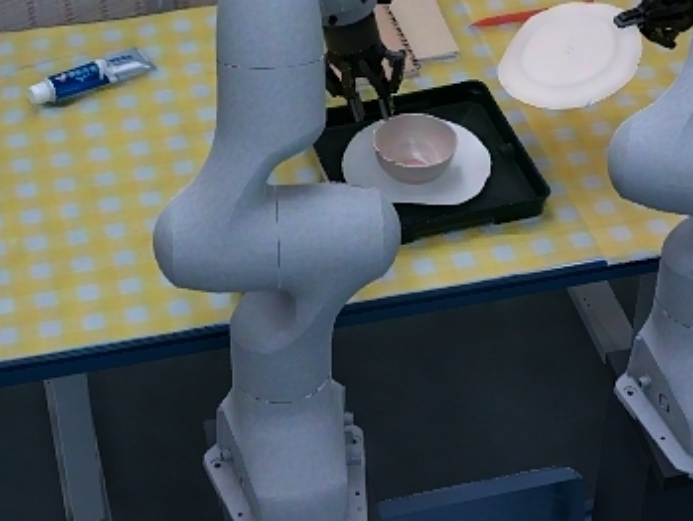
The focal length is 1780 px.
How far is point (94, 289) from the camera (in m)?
2.294
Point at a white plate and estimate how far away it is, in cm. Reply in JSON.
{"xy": [551, 50], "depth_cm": 243.7}
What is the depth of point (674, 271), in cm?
200.9
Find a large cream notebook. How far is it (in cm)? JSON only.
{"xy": [427, 32], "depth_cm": 273.3}
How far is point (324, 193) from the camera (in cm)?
183.3
